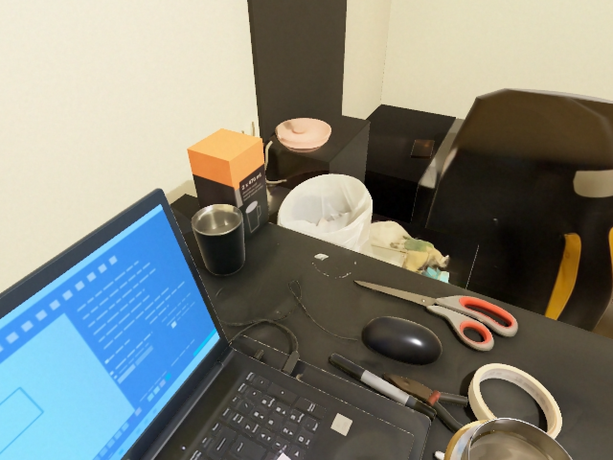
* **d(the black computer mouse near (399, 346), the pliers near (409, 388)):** 5.1 cm
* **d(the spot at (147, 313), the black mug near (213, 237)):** 21.3 cm
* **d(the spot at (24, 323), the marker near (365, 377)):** 36.0 cm
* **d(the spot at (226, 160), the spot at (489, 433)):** 48.2 cm
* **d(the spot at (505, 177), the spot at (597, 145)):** 24.2 cm
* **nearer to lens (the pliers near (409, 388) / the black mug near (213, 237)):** the pliers
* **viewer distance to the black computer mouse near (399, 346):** 50.7 cm
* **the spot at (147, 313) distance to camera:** 38.0 cm
